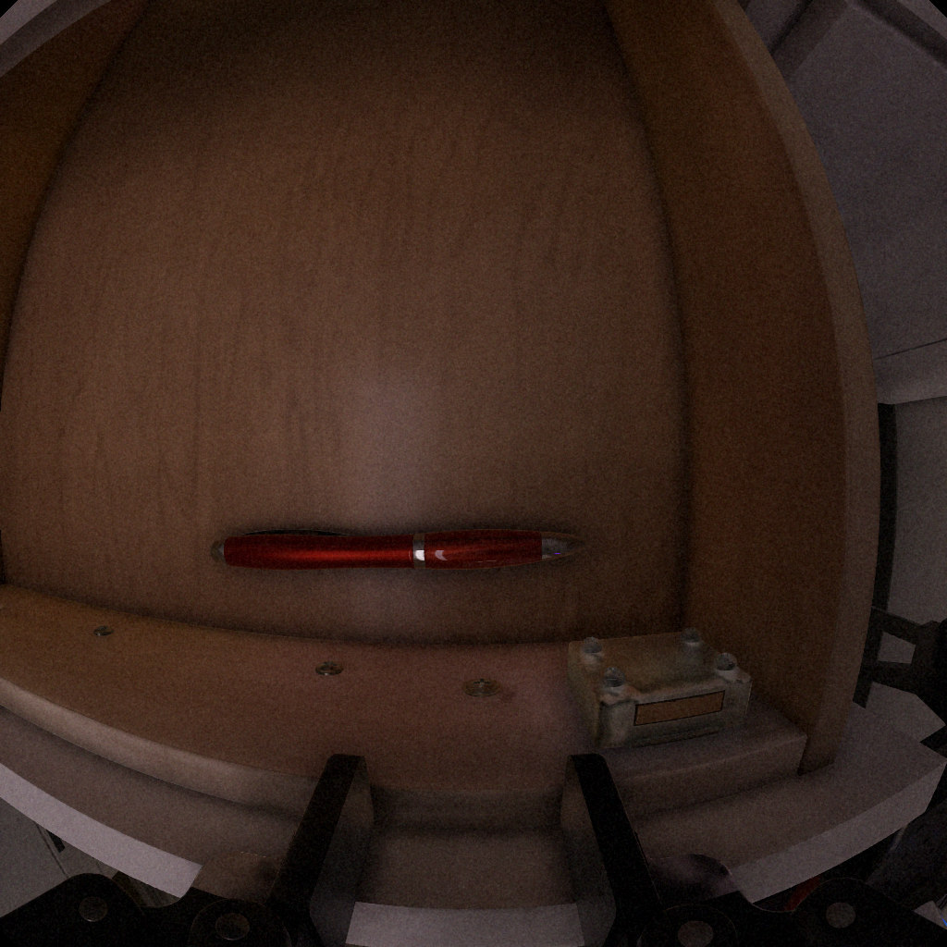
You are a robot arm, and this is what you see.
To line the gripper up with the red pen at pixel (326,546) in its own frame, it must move 3 cm up.
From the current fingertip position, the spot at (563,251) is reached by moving 4 cm right, 14 cm up and 9 cm forward.
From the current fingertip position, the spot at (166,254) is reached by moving 14 cm left, 16 cm up and 10 cm forward.
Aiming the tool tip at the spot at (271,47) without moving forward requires 11 cm left and 30 cm up.
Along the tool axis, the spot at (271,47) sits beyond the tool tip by 11 cm.
